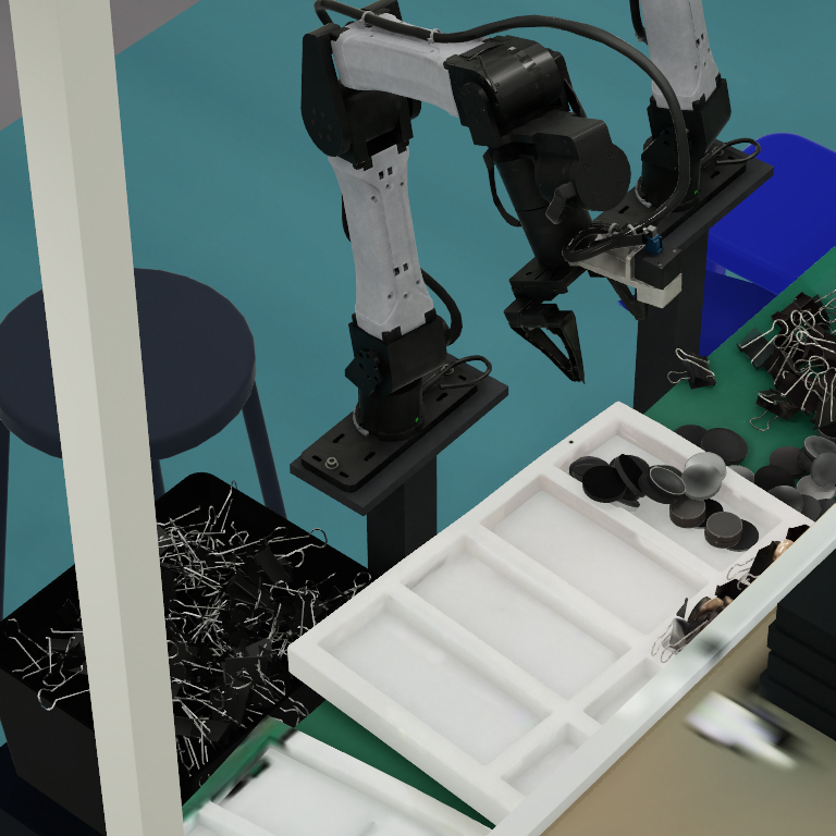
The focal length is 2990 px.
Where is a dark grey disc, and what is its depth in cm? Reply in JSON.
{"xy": [717, 521], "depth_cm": 281.3}
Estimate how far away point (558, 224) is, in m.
2.51
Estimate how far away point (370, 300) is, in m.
2.80
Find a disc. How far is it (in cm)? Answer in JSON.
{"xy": [705, 477], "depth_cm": 283.9}
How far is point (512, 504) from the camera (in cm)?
284.5
